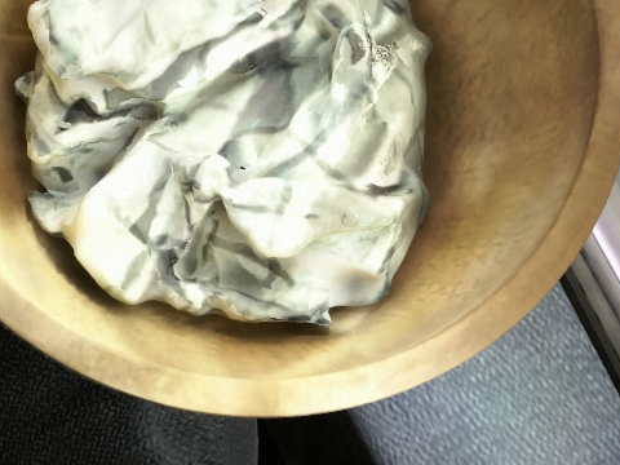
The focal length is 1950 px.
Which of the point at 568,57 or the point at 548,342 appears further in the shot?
the point at 548,342

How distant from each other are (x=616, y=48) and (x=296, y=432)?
1.075ft

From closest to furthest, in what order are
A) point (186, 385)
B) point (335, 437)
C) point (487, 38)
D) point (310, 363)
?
1. point (186, 385)
2. point (310, 363)
3. point (487, 38)
4. point (335, 437)

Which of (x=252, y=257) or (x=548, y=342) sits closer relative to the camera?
(x=252, y=257)

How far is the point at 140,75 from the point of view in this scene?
825mm

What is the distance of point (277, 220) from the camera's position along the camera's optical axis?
0.821 m

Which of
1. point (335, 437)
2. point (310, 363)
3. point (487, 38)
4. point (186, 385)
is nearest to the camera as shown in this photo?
point (186, 385)

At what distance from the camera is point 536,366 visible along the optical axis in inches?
36.41

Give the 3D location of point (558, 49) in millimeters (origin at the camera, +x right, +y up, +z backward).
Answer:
(107, 79, -839)

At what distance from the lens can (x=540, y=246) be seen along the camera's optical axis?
0.771 m

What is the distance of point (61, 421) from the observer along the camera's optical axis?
876 millimetres

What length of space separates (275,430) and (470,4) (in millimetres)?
307

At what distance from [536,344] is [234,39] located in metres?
0.212

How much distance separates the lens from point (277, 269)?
2.817 feet

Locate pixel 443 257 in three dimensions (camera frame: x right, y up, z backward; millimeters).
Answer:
(59, -11, -855)

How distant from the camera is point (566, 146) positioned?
0.815 metres

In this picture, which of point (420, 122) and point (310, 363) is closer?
point (310, 363)

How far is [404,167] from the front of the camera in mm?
860

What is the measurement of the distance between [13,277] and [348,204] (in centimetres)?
14.3

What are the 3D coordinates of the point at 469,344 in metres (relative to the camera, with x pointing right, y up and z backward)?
(0.062, -0.043, -0.755)

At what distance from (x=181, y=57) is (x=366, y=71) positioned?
0.080m

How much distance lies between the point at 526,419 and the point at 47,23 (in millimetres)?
297

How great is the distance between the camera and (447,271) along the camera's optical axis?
2.766 ft
